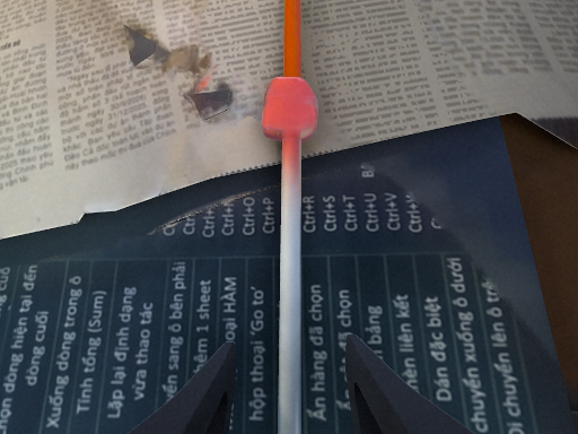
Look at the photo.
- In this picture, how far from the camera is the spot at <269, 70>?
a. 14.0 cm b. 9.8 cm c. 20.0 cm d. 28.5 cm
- a
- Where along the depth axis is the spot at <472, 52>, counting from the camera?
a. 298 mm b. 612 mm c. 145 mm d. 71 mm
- c
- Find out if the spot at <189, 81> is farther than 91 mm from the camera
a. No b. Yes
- b
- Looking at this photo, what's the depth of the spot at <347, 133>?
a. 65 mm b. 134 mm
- b
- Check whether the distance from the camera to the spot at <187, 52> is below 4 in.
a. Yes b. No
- b
